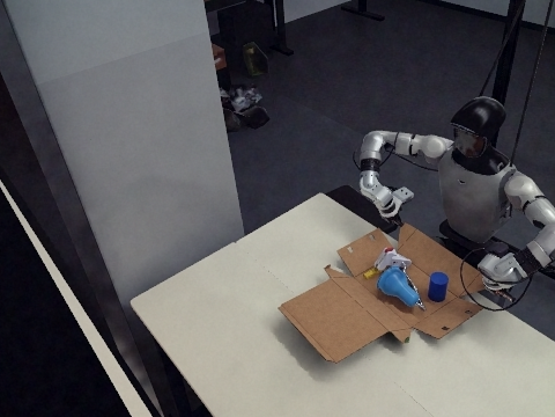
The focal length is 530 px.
Can you measure the pen cup at (434,291) to the desk lamp at (401,290)?
A: 0.06 meters
B: 0.09 meters
C: 0.15 meters
B
How much distance separates the camera from pixel (380,222)?
A: 1.23 meters
B: 2.49 meters
C: 0.60 meters
B
Camera distance of the desk lamp at (401,290)?
A: 2.61 meters
B: 1.53 meters
B
